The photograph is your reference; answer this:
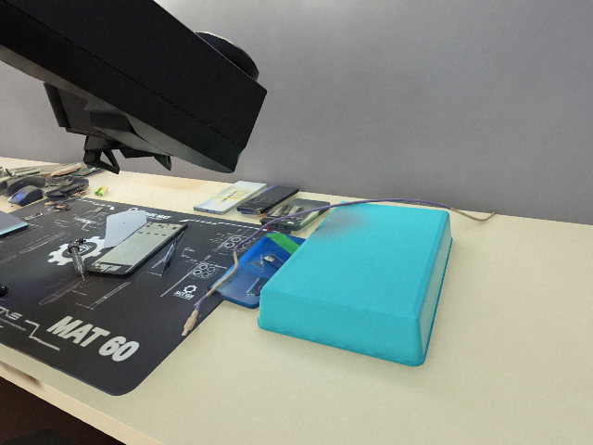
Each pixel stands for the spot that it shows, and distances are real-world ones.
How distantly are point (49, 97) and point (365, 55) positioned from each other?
1.522 ft

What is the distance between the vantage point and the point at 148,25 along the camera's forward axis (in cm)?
28.5

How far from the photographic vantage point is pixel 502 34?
51.7cm

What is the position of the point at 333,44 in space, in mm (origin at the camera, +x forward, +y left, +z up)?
(624, -61, 296)

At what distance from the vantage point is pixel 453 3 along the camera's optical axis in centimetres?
52.7

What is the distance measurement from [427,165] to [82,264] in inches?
22.11

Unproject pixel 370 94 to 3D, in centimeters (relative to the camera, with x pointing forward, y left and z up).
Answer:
(63.0, -12.4, 21.6)

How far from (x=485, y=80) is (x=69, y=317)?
0.643 meters

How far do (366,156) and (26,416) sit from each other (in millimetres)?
1342

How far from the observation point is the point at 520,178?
0.583 meters

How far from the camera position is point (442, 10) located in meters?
0.537

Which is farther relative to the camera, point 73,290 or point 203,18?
point 203,18

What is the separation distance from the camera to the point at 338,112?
2.193 feet

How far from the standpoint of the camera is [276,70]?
688 mm

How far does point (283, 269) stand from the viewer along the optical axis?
0.423 m

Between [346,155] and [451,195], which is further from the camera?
[346,155]

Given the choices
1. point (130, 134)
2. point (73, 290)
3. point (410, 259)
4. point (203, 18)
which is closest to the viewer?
point (130, 134)
